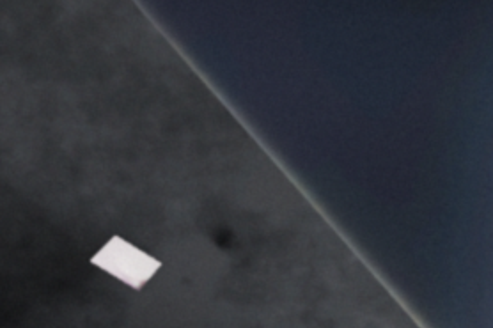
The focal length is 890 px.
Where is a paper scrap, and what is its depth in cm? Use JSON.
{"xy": [125, 268], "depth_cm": 71.6}
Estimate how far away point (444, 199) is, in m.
0.207
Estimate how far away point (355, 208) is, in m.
0.212
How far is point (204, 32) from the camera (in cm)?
18.5
